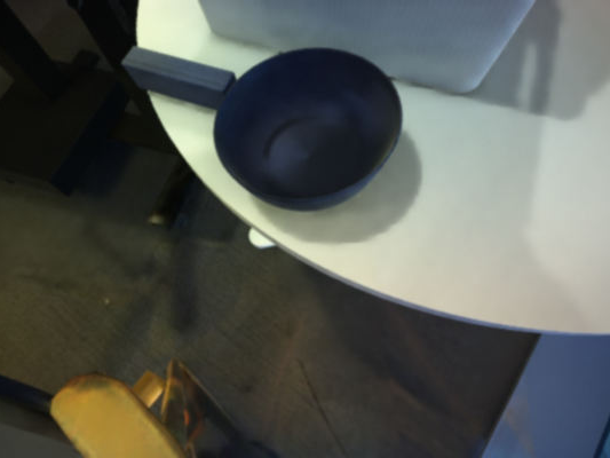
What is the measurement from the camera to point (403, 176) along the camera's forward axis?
37.9cm

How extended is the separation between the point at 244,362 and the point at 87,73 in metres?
1.072

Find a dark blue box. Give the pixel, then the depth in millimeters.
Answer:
[159, 68], 403 millimeters

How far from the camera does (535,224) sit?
349 mm

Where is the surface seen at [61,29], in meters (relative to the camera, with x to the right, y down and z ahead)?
(-1.089, -0.892, 1.638)

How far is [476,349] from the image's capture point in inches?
39.28

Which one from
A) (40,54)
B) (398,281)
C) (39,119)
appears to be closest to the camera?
(398,281)

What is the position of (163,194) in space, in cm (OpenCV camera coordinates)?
(-43.9, -10.8, 113.2)

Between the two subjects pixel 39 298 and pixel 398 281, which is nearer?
pixel 398 281

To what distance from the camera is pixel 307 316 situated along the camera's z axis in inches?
41.79

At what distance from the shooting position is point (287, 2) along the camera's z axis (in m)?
0.390

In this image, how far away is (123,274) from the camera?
114.8cm

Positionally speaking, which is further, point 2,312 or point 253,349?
point 2,312

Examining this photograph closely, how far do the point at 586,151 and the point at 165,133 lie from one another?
1.054 m

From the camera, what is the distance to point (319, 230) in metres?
0.361

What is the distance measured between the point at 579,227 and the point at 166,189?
3.478 feet

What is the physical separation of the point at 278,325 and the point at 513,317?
80.9 centimetres

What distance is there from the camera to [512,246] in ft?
1.120
